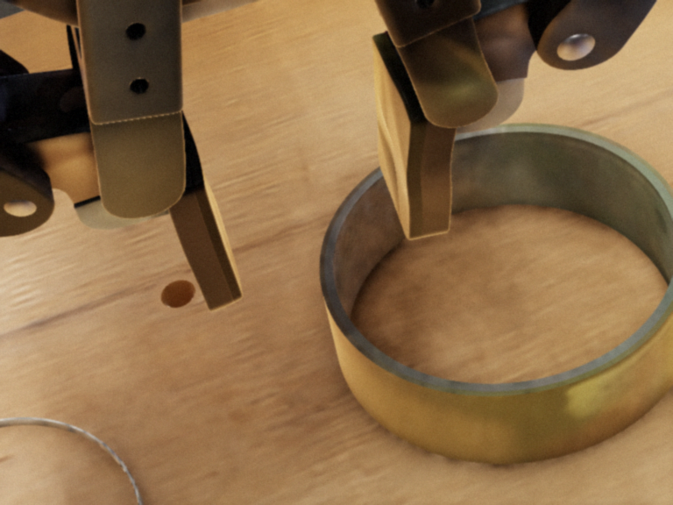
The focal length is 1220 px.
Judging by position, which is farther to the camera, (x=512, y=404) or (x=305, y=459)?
(x=305, y=459)

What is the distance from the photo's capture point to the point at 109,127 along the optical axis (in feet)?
0.538

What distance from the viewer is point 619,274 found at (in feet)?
0.990

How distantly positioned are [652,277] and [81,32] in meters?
0.193

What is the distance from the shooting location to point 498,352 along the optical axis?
293 millimetres

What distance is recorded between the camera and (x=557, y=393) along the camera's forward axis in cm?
25.5

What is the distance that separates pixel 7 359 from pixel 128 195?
0.510ft

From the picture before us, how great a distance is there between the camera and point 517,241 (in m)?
0.315

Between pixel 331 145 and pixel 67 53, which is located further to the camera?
pixel 67 53

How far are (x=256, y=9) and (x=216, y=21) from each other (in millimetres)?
13

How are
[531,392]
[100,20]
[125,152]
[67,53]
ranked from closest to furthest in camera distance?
[100,20] < [125,152] < [531,392] < [67,53]

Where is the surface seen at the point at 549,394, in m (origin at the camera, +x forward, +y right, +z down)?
(0.255, 0.045, 0.030)

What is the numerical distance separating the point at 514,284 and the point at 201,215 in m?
0.132

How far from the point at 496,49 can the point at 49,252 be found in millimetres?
193

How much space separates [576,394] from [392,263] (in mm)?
75

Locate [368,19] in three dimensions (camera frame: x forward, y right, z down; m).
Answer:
(0.385, 0.010, -0.073)

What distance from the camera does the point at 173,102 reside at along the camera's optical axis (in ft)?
0.506

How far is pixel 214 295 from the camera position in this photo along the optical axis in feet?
0.692

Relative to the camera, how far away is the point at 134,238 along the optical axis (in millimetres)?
340

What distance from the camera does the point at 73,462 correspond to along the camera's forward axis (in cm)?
29.4

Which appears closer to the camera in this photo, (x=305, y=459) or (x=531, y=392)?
(x=531, y=392)

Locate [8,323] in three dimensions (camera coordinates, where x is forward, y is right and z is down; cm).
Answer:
(32.7, -8.8, 1.9)

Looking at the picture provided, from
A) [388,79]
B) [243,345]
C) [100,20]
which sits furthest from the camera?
[243,345]
